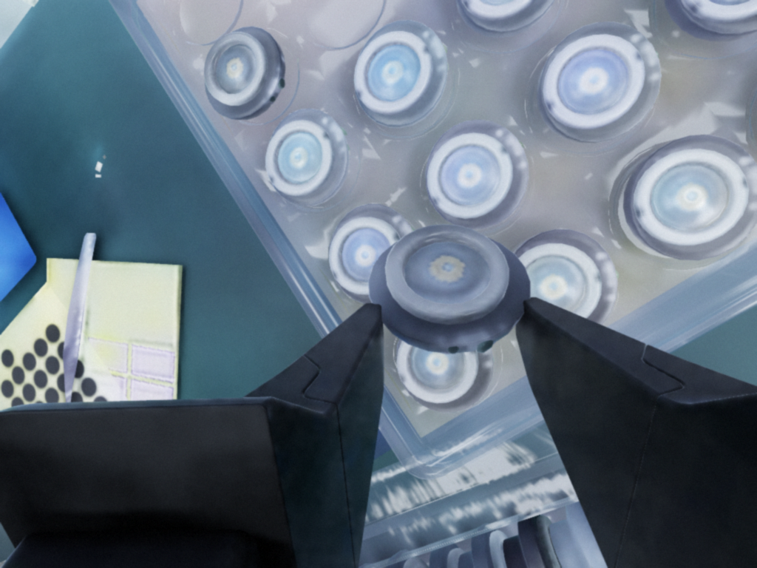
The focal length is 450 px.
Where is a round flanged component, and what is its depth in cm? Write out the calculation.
Location: (470, 271)
Edges: (380, 256), (515, 324)
Size in the image = sqrt((515 - 380)^2 + (324 - 256)^2) = 151 px
Physical size: about 3.8 cm
Depth = focal length * physical size / size in the image = 450 * 3.8 / 151 = 11.3 cm
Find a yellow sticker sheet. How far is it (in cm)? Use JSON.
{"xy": [119, 313], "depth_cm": 26.7}
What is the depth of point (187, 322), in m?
0.255
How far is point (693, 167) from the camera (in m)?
0.142
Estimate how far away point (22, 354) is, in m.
0.293
